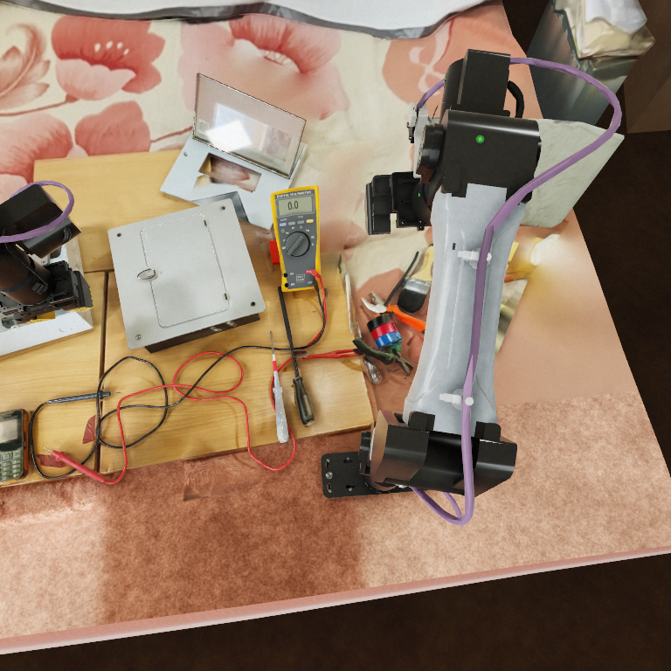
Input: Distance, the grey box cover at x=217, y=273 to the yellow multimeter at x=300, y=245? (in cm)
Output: roughly 16.3 cm
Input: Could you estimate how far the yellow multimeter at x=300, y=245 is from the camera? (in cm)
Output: roughly 85.6 cm
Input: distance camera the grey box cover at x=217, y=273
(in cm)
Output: roughly 84.7 cm
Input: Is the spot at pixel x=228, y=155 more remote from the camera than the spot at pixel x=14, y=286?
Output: yes
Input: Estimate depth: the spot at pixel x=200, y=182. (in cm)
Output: roughly 99.3 cm
